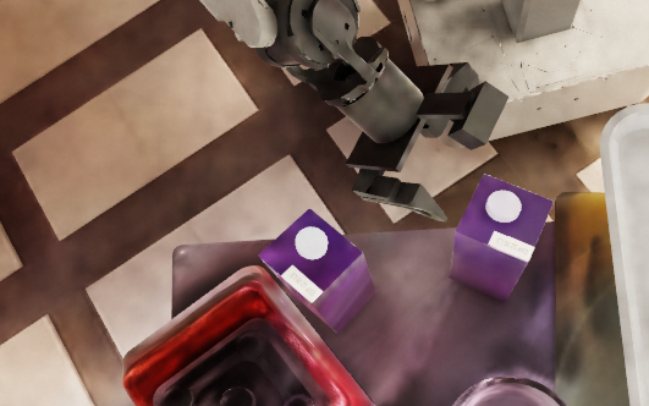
Tell me the depth offset from the point at x=642, y=295 to the point at x=521, y=47.
A) 0.80 metres
B) 0.55 metres
C) 0.38 metres
A
Pick the farther one: the point at x=347, y=88 or the purple carton at x=500, y=245.
A) the point at x=347, y=88
B) the purple carton at x=500, y=245
B
Tell me the distance from the viewpoint to the point at x=451, y=38.
A) 1.00 metres
B) 0.44 metres
C) 1.52 metres
D) 0.66 metres
C
What distance separates the point at x=604, y=32 from the camera?
A) 3.03 metres
B) 1.47 metres
B
How far from the camera would you say the point at x=428, y=38 is?
A) 1.52 metres
B) 0.87 metres
A
